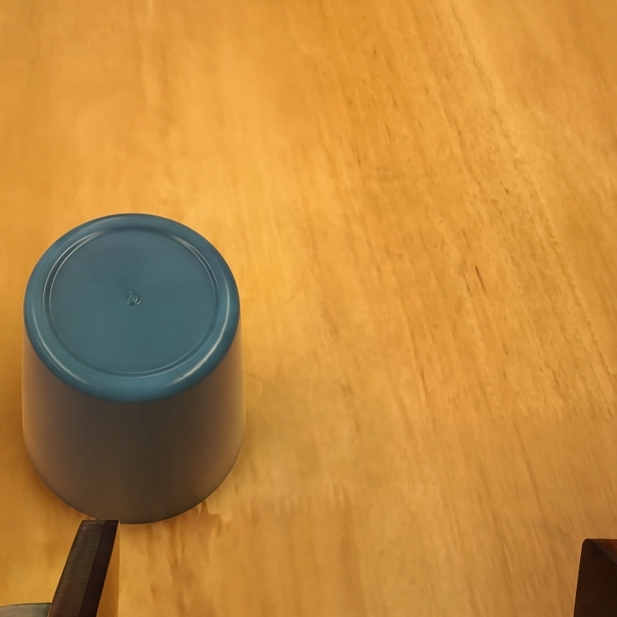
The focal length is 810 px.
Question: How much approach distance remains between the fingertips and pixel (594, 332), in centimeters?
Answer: roughly 15.2 centimeters

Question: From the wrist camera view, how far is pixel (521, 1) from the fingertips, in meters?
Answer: roughly 0.338 meters

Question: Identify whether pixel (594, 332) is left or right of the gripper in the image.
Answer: right

